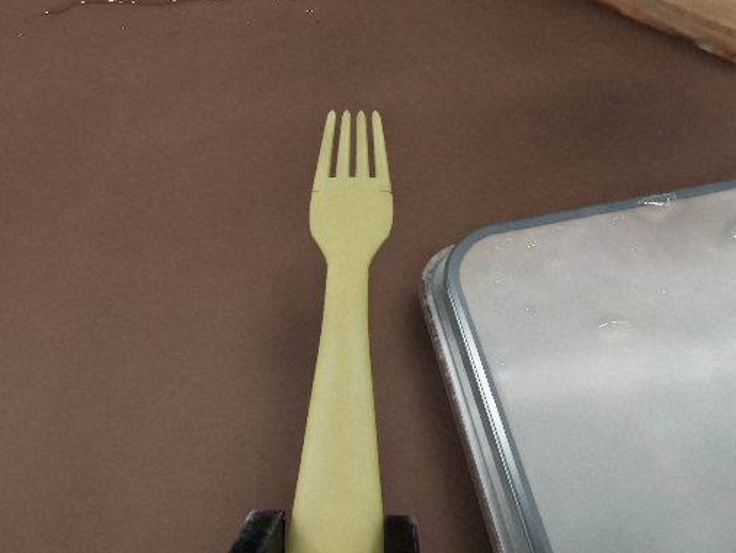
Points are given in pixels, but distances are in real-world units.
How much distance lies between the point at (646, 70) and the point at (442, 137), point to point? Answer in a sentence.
The real-world distance between the point at (646, 70) and the point at (442, 137) is approximately 5.0 in.
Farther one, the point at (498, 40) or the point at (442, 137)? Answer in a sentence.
Of the two, the point at (498, 40) and the point at (442, 137), the farther is the point at (498, 40).
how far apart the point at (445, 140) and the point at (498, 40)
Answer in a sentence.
In the real scene, the point at (445, 140) and the point at (498, 40) are separated by 3.5 in, point to point.
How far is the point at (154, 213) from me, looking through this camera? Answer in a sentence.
By my estimate, the point at (154, 213) is 9.5 in from the camera.
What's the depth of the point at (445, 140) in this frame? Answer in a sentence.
The distance between the lens and the point at (445, 140) is 10.2 in.
